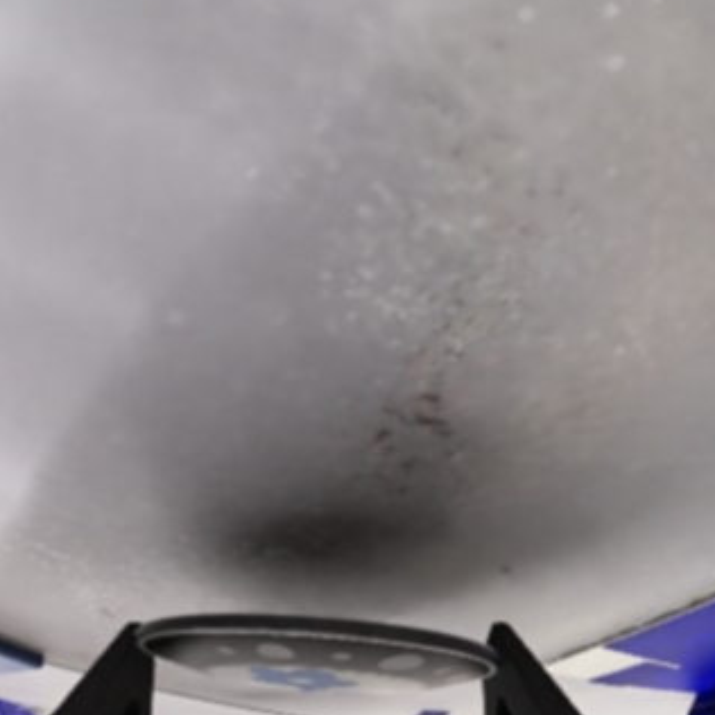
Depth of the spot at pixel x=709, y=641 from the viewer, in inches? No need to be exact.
approximately 7 inches
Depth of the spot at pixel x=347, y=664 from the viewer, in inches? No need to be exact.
approximately 3 inches
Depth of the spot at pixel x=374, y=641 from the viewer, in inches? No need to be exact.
approximately 3 inches
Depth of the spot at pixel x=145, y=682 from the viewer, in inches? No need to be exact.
approximately 4 inches
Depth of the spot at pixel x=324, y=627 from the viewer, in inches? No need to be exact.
approximately 3 inches
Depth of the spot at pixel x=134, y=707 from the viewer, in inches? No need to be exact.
approximately 4 inches
